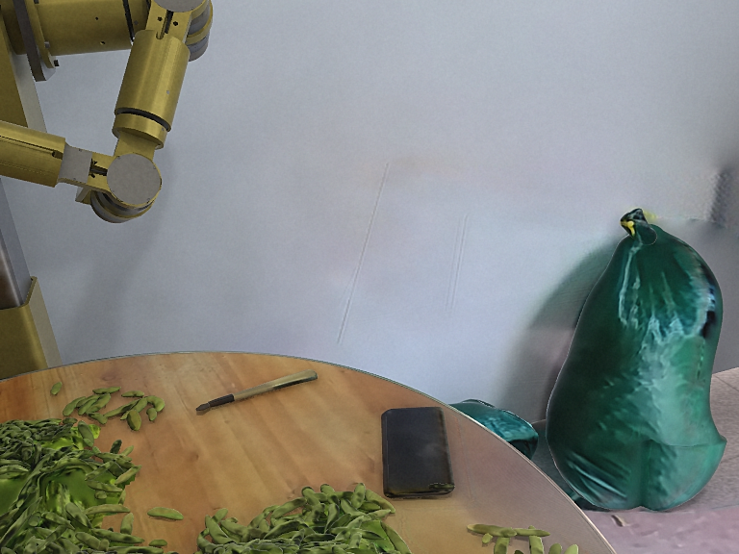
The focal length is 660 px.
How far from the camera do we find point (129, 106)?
3.047ft

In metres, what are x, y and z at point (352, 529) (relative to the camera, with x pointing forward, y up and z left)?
(0.668, -0.257, 0.017)

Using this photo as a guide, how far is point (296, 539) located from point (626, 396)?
1.197 metres

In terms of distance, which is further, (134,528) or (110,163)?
(110,163)

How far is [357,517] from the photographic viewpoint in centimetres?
68.6

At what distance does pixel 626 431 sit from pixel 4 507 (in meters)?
1.362

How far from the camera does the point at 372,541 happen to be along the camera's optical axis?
2.194ft

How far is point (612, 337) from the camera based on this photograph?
1734 millimetres

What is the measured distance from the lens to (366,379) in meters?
0.971

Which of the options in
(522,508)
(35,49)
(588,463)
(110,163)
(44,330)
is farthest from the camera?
(588,463)

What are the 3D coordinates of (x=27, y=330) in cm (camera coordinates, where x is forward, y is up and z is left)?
(111.8, -9.1, 58.2)

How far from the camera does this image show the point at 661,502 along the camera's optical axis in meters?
1.666

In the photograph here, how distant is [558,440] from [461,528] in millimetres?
1036

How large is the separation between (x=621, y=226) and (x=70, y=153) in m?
1.450

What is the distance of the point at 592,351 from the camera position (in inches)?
68.31

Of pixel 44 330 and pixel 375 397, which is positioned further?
pixel 44 330

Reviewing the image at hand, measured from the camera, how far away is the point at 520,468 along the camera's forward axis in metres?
0.778
